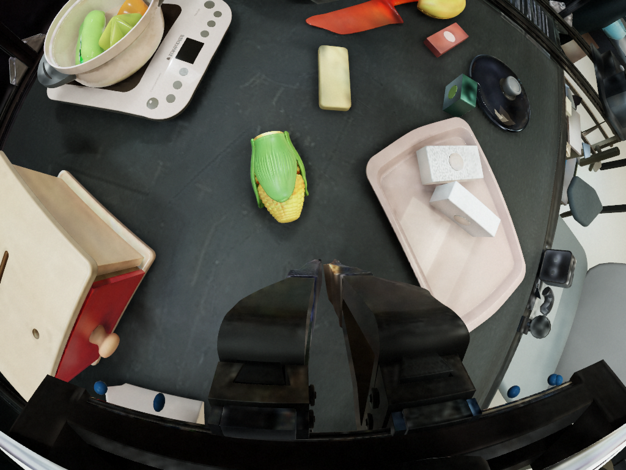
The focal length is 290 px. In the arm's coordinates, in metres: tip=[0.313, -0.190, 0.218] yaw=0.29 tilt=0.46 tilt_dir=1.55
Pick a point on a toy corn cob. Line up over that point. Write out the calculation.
Toy corn cob: pixel (278, 183)
Spot straight below the gripper: (296, 253)
Offset right in the picture ≈ -0.018 m
Offset up in the picture ≈ 0.055 m
Picture right, in the arm's axes = (cos(yaw), sin(yaw)) = (cos(0.29), sin(0.29)) = (0.958, 0.286)
Picture up, in the arm's axes = (-sin(yaw), cos(yaw)) = (-0.286, 0.958)
Move = offset right * picture right + offset up * picture up = -0.018 * (0.958, 0.286) + 0.055 * (-0.286, 0.958) = (-0.033, 0.048) m
New position = tip + move = (0.313, -0.190) + (-0.033, 0.048) = (0.280, -0.142) m
Length of the move = sqrt((-0.033)^2 + 0.048^2) = 0.058 m
Lined up to begin with (within 0.02 m)? 0.058 >= 0.02, so no
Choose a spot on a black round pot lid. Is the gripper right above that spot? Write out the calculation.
Black round pot lid: pixel (502, 95)
Spot straight below the gripper: (296, 253)
Offset right in the picture ≈ 0.260 m
Offset up in the picture ≈ 0.196 m
Picture right, in the arm's axes = (cos(yaw), sin(yaw)) = (cos(0.29), sin(0.29)) = (0.958, 0.286)
Picture up, in the arm's axes = (-sin(yaw), cos(yaw)) = (-0.286, 0.958)
Move = offset right * picture right + offset up * picture up = 0.260 * (0.958, 0.286) + 0.196 * (-0.286, 0.958) = (0.193, 0.262) m
New position = tip + move = (0.313, -0.190) + (0.193, 0.262) = (0.506, 0.072) m
Length of the move = sqrt(0.193^2 + 0.262^2) = 0.325 m
Lined up (within 0.02 m)? 0.325 >= 0.02, so no
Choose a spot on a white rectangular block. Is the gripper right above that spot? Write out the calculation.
White rectangular block: pixel (441, 160)
Spot straight below the gripper: (296, 253)
Offset right in the picture ≈ 0.140 m
Offset up in the picture ≈ 0.090 m
Picture right, in the arm's axes = (cos(yaw), sin(yaw)) = (cos(0.29), sin(0.29)) = (0.958, 0.286)
Picture up, in the arm's axes = (-sin(yaw), cos(yaw)) = (-0.286, 0.958)
Move = offset right * picture right + offset up * picture up = 0.140 * (0.958, 0.286) + 0.090 * (-0.286, 0.958) = (0.108, 0.126) m
New position = tip + move = (0.313, -0.190) + (0.108, 0.126) = (0.421, -0.064) m
Length of the move = sqrt(0.108^2 + 0.126^2) = 0.166 m
Lined up (within 0.02 m)? 0.166 >= 0.02, so no
